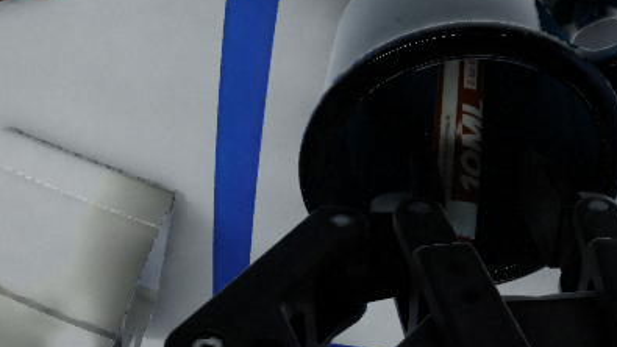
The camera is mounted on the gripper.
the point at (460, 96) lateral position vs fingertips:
5 mm to the left
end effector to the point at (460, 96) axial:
23 mm
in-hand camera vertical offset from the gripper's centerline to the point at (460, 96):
19 mm up
